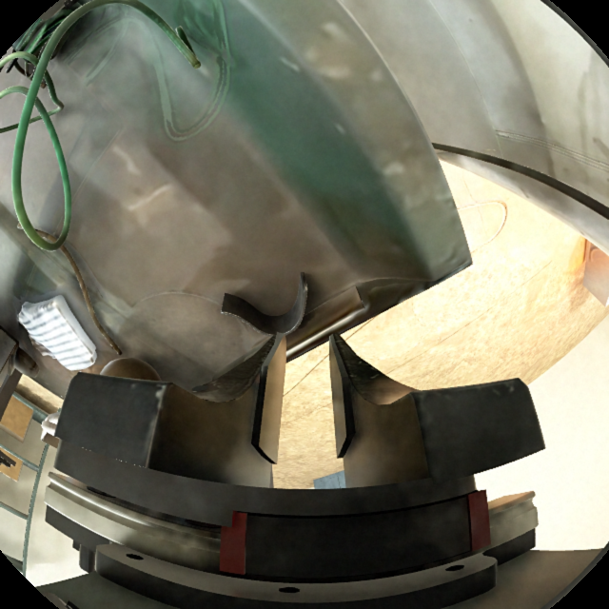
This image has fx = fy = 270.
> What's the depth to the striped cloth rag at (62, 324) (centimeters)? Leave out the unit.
16.3
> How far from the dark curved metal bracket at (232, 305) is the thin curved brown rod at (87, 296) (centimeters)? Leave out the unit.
12.3
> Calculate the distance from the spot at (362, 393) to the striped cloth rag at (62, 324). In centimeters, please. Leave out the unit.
24.0
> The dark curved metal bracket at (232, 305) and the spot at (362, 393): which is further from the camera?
dark curved metal bracket at (232, 305)
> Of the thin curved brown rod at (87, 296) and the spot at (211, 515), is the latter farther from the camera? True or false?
false
